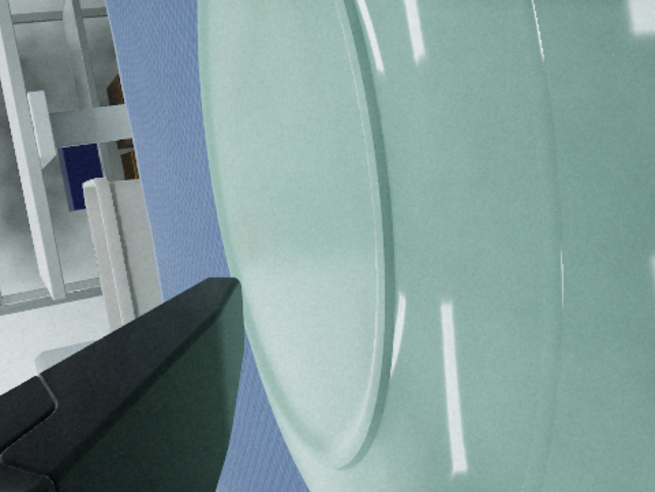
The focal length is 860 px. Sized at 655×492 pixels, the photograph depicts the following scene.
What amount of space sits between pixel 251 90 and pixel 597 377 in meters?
0.101

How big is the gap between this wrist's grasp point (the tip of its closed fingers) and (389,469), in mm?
33

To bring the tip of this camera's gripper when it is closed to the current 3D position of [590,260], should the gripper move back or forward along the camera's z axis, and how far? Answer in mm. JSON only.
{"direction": "back", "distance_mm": 24}

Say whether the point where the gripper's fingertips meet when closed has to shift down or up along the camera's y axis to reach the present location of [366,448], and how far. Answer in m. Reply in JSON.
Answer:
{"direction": "down", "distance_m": 0.023}

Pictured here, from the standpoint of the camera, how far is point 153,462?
7.8 cm

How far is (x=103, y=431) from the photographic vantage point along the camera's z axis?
67 mm

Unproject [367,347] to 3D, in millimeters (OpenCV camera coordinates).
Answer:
(6, 15, 129)

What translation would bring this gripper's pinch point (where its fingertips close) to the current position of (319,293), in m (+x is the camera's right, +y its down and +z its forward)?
(-0.018, -0.001, 0.038)

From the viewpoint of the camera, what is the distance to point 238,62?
0.176m

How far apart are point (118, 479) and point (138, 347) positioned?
1.6cm

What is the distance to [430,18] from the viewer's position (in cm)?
9.6

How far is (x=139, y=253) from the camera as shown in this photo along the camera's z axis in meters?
1.444

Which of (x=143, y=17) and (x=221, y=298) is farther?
(x=143, y=17)

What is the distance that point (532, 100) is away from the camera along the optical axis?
0.087 meters

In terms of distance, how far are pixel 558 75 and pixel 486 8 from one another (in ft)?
0.037

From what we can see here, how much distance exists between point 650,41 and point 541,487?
0.052 m

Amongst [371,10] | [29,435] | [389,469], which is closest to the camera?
[29,435]

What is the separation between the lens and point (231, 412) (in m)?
0.103

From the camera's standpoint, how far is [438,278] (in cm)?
10.4

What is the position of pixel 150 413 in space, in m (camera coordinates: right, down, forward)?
(-0.016, 0.015, 0.077)

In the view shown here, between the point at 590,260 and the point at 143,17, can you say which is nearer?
the point at 590,260

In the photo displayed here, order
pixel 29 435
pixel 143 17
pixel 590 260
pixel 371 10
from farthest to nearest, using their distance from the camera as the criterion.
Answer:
1. pixel 143 17
2. pixel 371 10
3. pixel 590 260
4. pixel 29 435

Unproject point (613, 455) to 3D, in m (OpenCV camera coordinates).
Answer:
(0.031, 0.023, 0.092)

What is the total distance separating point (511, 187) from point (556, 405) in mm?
25

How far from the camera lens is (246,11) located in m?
0.163

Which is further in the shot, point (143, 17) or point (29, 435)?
point (143, 17)
